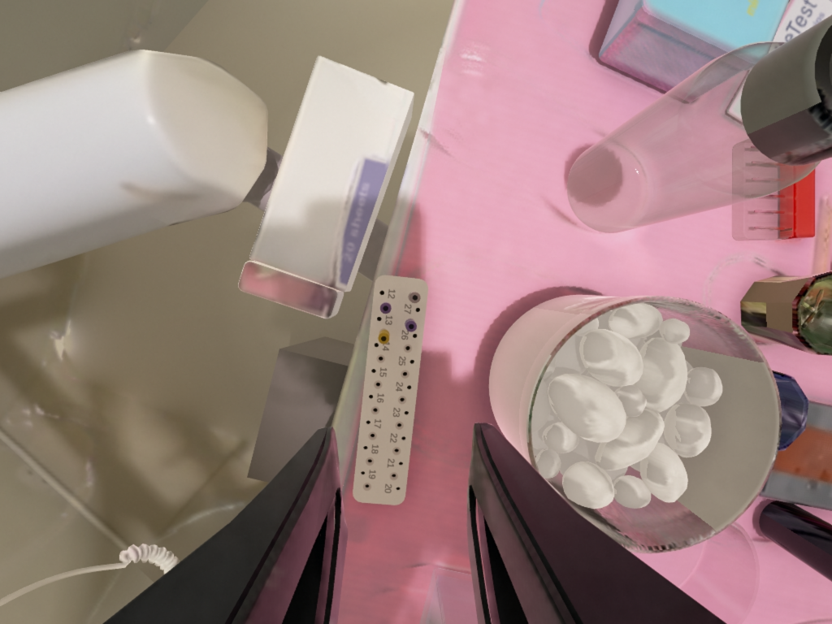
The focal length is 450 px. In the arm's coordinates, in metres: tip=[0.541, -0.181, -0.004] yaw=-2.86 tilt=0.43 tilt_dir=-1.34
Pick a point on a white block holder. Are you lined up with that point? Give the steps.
White block holder: pixel (387, 398)
Going straight down, the gripper lands at: (397, 386)
Offset right in the picture ≈ -0.003 m
Offset up in the picture ≈ -0.004 m
Picture right, in the arm's axes = (cos(yaw), sin(yaw)) = (cos(-2.86), sin(-2.86)) = (-0.961, -0.278)
Picture up, in the arm's axes = (-sin(yaw), cos(yaw)) = (0.278, -0.961)
Move = offset right × picture right + offset up × picture up = -0.003 × (-0.961, -0.278) + (-0.004) × (0.278, -0.961) = (0.002, 0.005) m
New position = tip + move = (0.541, -0.181) + (0.002, 0.005) = (0.543, -0.176) m
Distance to move = √(0.002² + 0.005²) = 0.005 m
Lined up (within 0.02 m)? 0.005 < 0.02, so yes
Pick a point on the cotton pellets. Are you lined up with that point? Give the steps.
Cotton pellets: pixel (602, 407)
Going straight down, the gripper lands at: (397, 386)
Offset right in the picture ≈ 0.062 m
Offset up in the picture ≈ -0.003 m
Picture right, in the arm's axes = (cos(yaw), sin(yaw)) = (cos(-2.86), sin(-2.86)) = (-0.961, -0.278)
Picture up, in the arm's axes = (-sin(yaw), cos(yaw)) = (0.278, -0.961)
Move = offset right × picture right + offset up × picture up = 0.062 × (-0.961, -0.278) + (-0.003) × (0.278, -0.961) = (-0.060, -0.014) m
New position = tip + move = (0.541, -0.181) + (-0.060, -0.014) = (0.481, -0.195) m
Distance to move = √((-0.060)² + (-0.014)²) = 0.062 m
Lined up (within 0.02 m)? 0.062 ≥ 0.02, so no
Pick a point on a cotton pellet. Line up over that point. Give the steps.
Cotton pellet: pixel (645, 314)
Going straight down, the gripper lands at: (397, 386)
Offset right in the picture ≈ 0.080 m
Offset up in the picture ≈ 0.024 m
Picture right, in the arm's axes = (cos(yaw), sin(yaw)) = (cos(-2.86), sin(-2.86)) = (-0.961, -0.278)
Picture up, in the arm's axes = (-sin(yaw), cos(yaw)) = (0.278, -0.961)
Move = offset right × picture right + offset up × picture up = 0.080 × (-0.961, -0.278) + 0.024 × (0.278, -0.961) = (-0.070, -0.045) m
New position = tip + move = (0.541, -0.181) + (-0.070, -0.045) = (0.471, -0.226) m
Distance to move = √((-0.070)² + (-0.045)²) = 0.083 m
Lined up to begin with (within 0.02 m)? 0.083 ≥ 0.02, so no
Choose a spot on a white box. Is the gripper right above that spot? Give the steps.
White box: pixel (339, 117)
Going straight down, the gripper lands at: (397, 386)
Offset right in the picture ≈ -0.020 m
Offset up in the picture ≈ 0.106 m
Picture right, in the arm's axes = (cos(yaw), sin(yaw)) = (cos(-2.86), sin(-2.86)) = (-0.961, -0.278)
Picture up, in the arm's axes = (-sin(yaw), cos(yaw)) = (0.278, -0.961)
Move = offset right × picture right + offset up × picture up = -0.020 × (-0.961, -0.278) + 0.106 × (0.278, -0.961) = (0.049, -0.096) m
New position = tip + move = (0.541, -0.181) + (0.049, -0.096) = (0.590, -0.277) m
Distance to move = √(0.049² + (-0.096)²) = 0.108 m
Lined up (within 0.02 m)? 0.108 ≥ 0.02, so no
